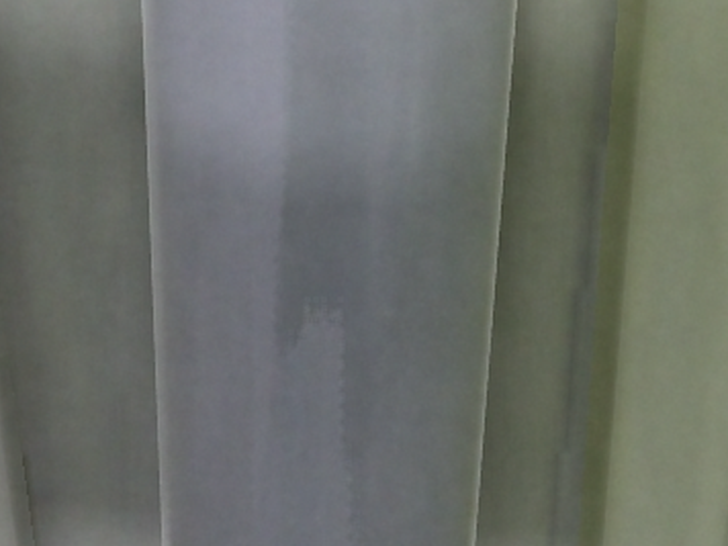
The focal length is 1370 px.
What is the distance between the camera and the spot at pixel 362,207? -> 13.2 centimetres
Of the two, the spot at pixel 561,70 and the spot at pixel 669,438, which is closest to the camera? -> the spot at pixel 669,438
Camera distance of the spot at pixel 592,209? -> 17.5 centimetres
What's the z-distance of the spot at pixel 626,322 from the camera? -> 17.2 centimetres
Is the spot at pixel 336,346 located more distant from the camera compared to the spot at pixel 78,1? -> no
